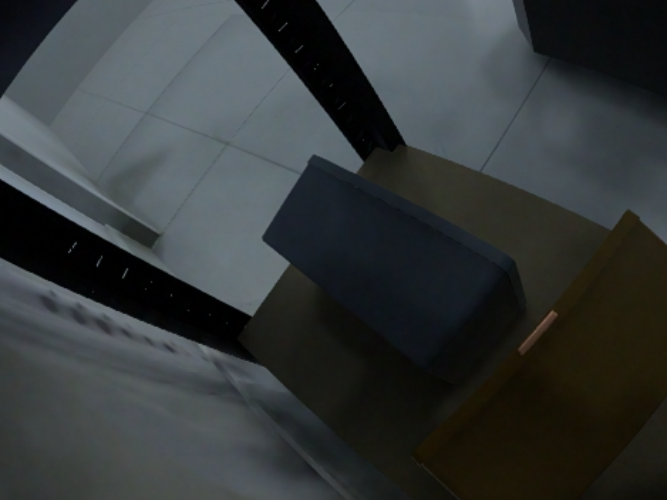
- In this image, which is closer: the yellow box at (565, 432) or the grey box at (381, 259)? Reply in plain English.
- The yellow box is closest.
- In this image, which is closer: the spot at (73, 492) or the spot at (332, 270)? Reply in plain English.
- The spot at (73, 492) is closest.
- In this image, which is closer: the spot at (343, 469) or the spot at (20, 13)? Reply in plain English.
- The spot at (20, 13) is closest.
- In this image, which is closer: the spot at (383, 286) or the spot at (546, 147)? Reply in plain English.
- The spot at (383, 286) is closest.
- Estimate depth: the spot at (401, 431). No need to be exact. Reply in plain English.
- It's 34 cm away.
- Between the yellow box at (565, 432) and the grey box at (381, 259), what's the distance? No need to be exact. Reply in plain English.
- My estimate is 18 cm.
